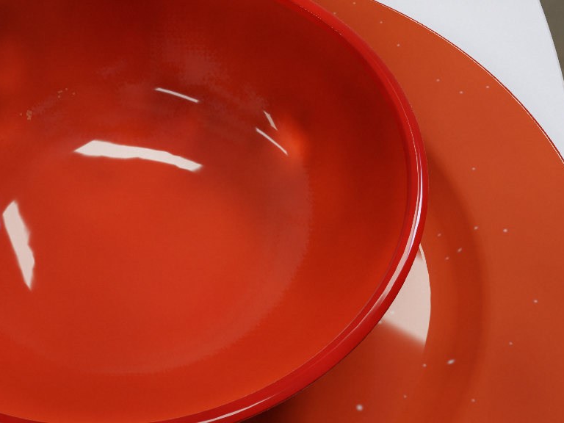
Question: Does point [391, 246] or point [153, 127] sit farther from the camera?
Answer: point [153, 127]

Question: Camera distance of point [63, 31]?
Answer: 296 millimetres

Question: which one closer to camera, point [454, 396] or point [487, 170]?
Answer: point [454, 396]

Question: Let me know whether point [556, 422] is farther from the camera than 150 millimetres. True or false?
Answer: true

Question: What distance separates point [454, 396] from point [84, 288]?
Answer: 115 millimetres

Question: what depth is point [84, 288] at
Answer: 280 millimetres

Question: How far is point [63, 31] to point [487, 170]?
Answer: 145 millimetres

